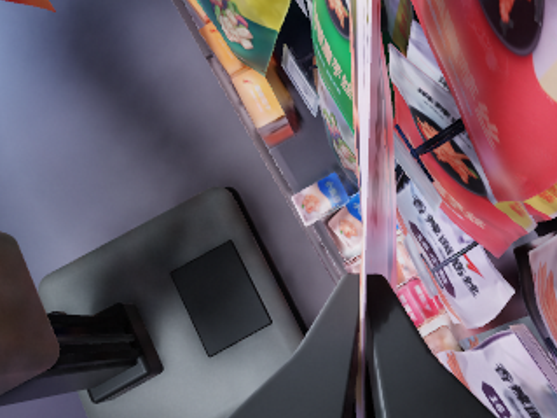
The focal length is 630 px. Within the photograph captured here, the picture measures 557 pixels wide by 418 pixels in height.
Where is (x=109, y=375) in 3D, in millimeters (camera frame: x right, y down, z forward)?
(-311, 306, 1214)

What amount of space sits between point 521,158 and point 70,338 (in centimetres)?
89.7

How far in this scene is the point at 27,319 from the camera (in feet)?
2.262

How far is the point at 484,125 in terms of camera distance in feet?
0.975

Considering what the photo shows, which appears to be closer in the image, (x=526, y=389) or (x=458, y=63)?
(x=458, y=63)

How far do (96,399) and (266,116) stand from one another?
63.9 cm

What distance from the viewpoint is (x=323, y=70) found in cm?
71.2

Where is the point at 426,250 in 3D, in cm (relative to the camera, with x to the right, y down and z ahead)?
(22.8, 6.5, 95.2)

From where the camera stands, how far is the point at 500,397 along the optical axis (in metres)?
0.871

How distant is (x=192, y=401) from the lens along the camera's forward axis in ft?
4.328

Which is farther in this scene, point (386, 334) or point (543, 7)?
point (543, 7)

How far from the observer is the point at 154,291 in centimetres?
137.6

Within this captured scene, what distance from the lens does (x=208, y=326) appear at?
133.5cm

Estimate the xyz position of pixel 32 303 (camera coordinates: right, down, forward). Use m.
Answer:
(-0.265, 0.101, 0.716)

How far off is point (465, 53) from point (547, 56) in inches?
2.98

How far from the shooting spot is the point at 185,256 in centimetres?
137.9

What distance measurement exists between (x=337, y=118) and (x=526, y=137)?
29.72 inches

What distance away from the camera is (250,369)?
131.1 centimetres

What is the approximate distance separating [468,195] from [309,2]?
0.473 meters

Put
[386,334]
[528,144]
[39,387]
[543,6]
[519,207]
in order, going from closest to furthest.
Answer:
1. [386,334]
2. [543,6]
3. [528,144]
4. [519,207]
5. [39,387]

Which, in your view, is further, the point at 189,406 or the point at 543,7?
the point at 189,406

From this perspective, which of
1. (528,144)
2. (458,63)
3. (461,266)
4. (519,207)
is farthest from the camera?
(461,266)

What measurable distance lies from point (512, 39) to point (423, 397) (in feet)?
0.656
